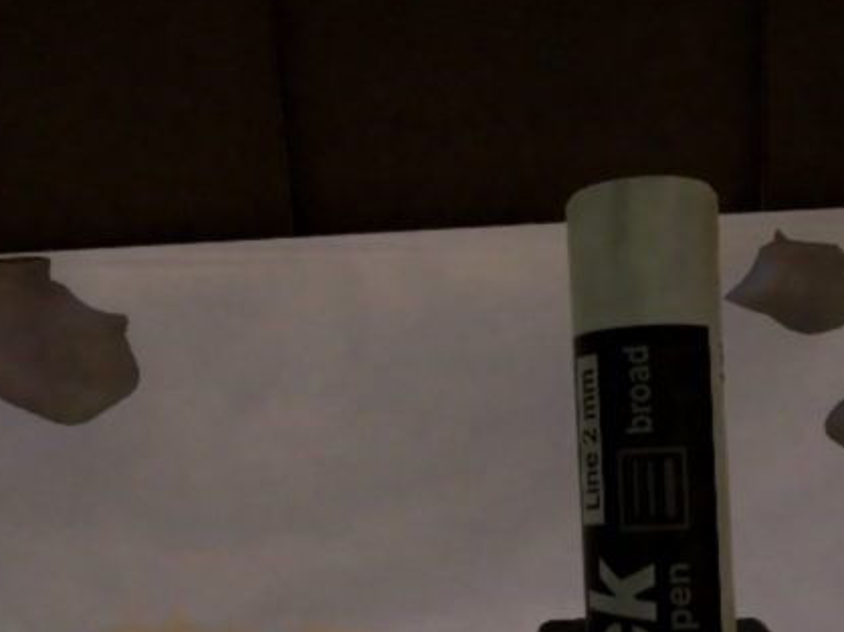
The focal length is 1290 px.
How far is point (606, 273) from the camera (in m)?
0.151
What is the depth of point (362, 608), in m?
0.266
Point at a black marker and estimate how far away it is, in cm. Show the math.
Position in the image: (628, 481)
Edges: (581, 548), (732, 541)
Apparent span = √((732 − 581)² + (548 − 541)²) = 151 px
True span ≈ 1.8 cm
Distance from the camera = focal length × true span / apparent span = 1290 × 1.8 / 151 = 15.4 cm
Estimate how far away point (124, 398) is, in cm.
26.1
